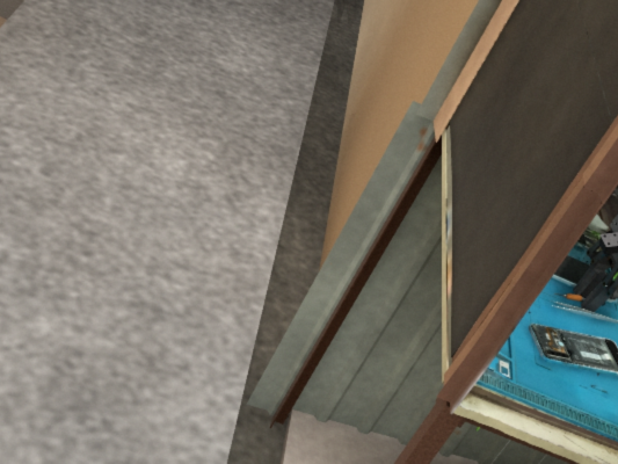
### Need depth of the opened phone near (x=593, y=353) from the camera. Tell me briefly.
About 1.5 meters from the camera.

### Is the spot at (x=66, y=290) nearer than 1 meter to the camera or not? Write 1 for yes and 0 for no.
0

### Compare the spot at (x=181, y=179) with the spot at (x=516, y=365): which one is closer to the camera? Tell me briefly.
The spot at (x=516, y=365), it seems.

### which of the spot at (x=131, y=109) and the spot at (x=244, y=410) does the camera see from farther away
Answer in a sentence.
The spot at (x=131, y=109), it's more distant.

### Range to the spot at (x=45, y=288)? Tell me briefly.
About 2.5 meters from the camera.

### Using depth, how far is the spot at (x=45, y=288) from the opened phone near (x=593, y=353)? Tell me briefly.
~1.4 meters

